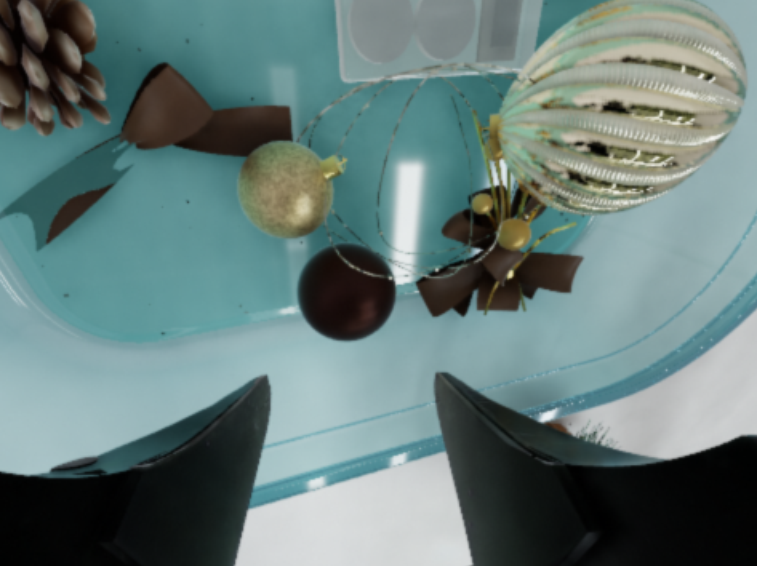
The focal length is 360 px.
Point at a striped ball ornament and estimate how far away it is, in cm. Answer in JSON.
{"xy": [592, 146], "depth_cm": 12.4}
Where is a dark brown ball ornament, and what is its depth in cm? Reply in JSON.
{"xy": [333, 315], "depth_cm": 15.5}
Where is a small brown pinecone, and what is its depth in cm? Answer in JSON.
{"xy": [26, 18], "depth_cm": 8.9}
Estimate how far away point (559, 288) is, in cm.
20.0
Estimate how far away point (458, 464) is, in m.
0.114
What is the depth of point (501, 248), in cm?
17.7
